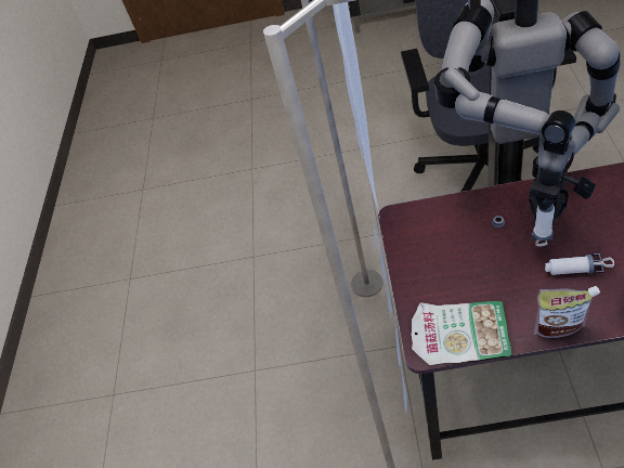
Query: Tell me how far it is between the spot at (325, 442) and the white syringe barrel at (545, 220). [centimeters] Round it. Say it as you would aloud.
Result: One hundred twenty-two centimetres.
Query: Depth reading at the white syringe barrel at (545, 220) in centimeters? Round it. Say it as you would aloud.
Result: One hundred sixty-seven centimetres.
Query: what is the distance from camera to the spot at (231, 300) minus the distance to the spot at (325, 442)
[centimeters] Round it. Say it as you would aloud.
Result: Fifty-one centimetres.
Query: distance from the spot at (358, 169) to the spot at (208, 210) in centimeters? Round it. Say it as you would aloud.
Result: Seventy-nine centimetres.
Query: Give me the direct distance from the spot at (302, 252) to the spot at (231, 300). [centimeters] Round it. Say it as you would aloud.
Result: Thirty-nine centimetres.
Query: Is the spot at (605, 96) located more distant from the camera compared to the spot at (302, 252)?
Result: No.
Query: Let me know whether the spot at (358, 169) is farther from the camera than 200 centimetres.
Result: Yes.
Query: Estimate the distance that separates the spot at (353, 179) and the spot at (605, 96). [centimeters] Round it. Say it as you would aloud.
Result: One hundred fifty-two centimetres.
